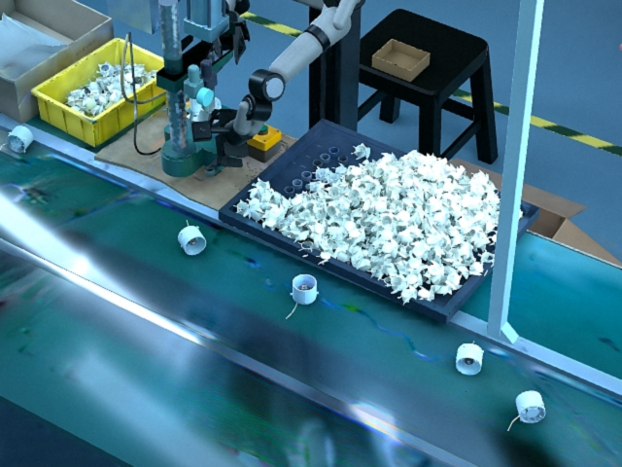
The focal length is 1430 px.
Compute the depth of the white cylinder at (528, 405) in camera coordinates.
(1) 21.9 ft (2) 14.0 ft (3) 5.7 ft (4) 9.0 ft
(4) 9.0 ft
Could you estimate how far the open box at (405, 61) is from the camera?
(1) 8.2 ft (2) 13.5 ft
(2) 13.5 ft
Depth estimate for the point at (600, 394), please.
(1) 14.6 ft (2) 9.3 ft
(2) 9.3 ft
